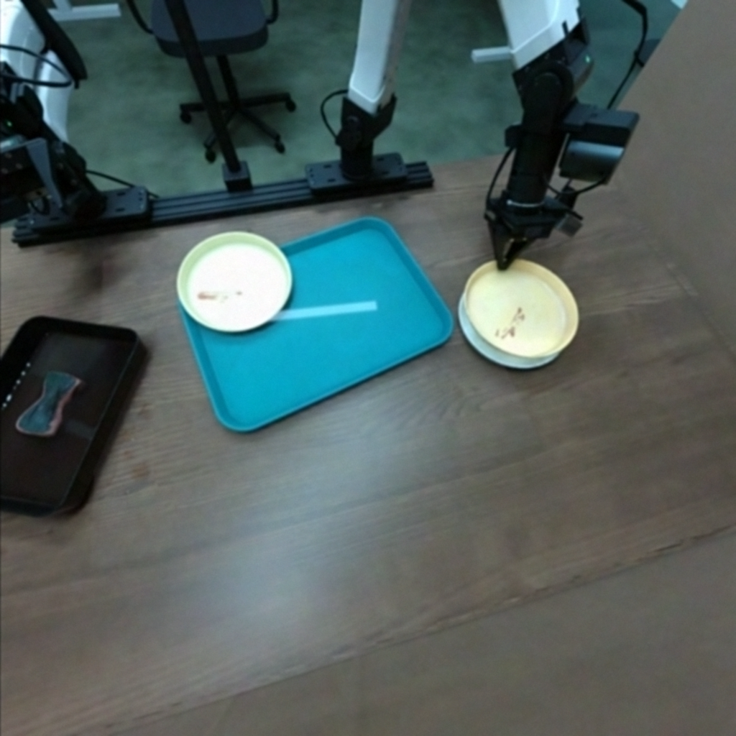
Operator: How far off is the pale yellow plate located at 233,274 from whoever took this picture (inches)? No need to be exact. Digits only.
Robot: 23
Operator: In terms of depth, which comes first from the camera: the surface at 660,287 or the surface at 180,158?
Robot: surface at 660,287
Operator: How far is the surface at 42,168 from where the picture was taken (inches)? No need to be exact. Digits only.
Robot: 14
Operator: Find the distance between the surface at 363,108 and the camera. (in inches) No need to be exact. Digits only.
Robot: 21
Operator: Tell me how far into the scene the surface at 438,115 sits, measured from the camera. (in inches) No need to be exact. Digits only.
Robot: 79
